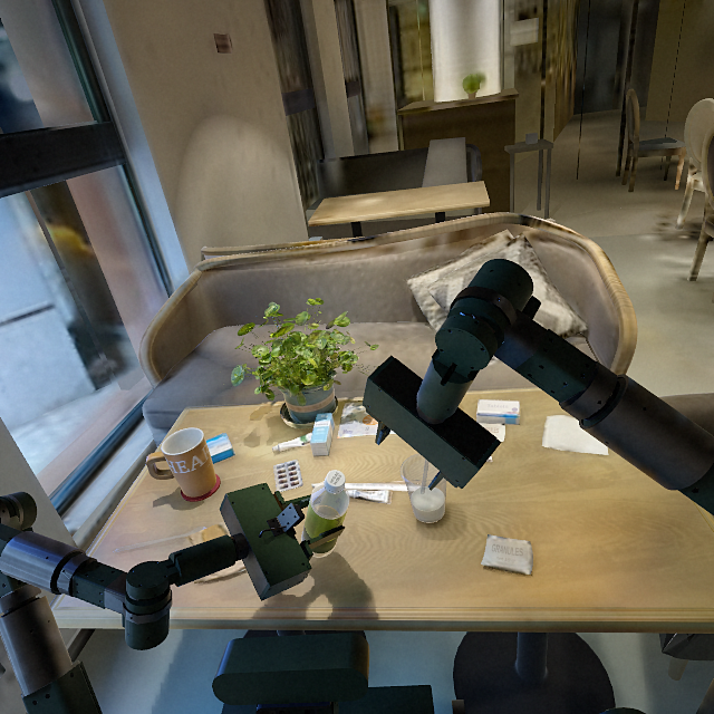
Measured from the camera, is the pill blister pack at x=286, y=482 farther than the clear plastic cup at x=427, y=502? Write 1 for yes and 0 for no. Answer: 1
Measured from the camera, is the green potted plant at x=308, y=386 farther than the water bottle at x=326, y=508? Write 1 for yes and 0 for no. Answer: 1
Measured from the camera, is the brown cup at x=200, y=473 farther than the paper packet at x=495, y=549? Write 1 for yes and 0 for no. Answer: 1
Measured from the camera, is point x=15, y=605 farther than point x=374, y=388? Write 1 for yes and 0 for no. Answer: 1
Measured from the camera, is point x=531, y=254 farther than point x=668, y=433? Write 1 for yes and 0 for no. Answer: 1
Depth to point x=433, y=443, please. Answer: 54.7 cm.
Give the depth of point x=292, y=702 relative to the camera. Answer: 49.4 cm.
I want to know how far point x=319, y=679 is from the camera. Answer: 48.3 cm.
